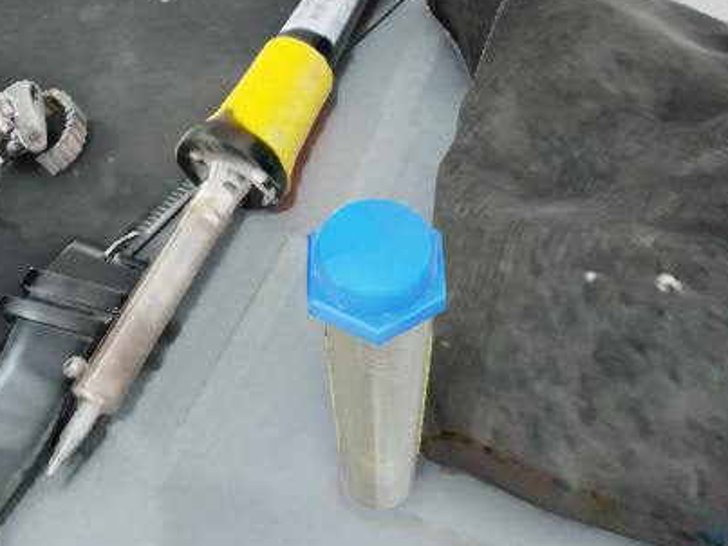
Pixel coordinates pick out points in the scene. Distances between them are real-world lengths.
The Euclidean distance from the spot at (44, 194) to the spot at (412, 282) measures 16.9 cm.
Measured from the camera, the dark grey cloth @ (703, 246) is 20.6 cm away.
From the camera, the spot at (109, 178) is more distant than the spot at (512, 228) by 5.7 cm.
